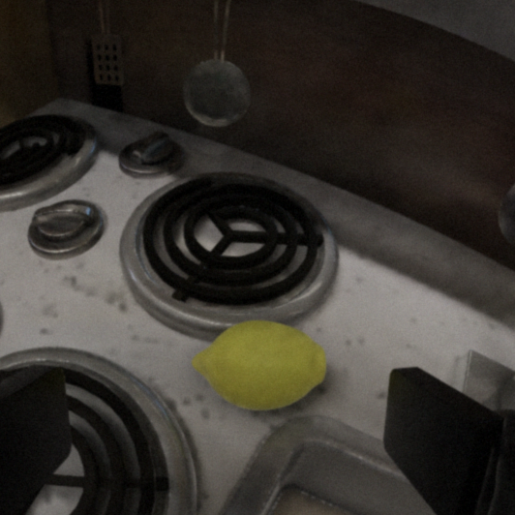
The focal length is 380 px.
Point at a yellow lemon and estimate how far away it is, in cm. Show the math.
Pixel: (237, 375)
Opposite edges: (223, 398), (302, 332)
Size in the image = √((302 - 223)² + (398 - 332)²) = 103 px
True size ≈ 4.3 cm
Depth = focal length × true size / size in the image = 380 × 4.3 / 103 = 15.9 cm
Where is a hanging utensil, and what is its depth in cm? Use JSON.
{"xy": [212, 88], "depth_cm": 21.7}
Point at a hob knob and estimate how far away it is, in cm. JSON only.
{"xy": [64, 215], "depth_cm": 22.2}
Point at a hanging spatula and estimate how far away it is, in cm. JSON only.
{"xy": [102, 39], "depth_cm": 22.3}
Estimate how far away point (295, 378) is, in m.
0.15
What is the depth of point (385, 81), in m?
0.21
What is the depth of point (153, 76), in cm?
30.0
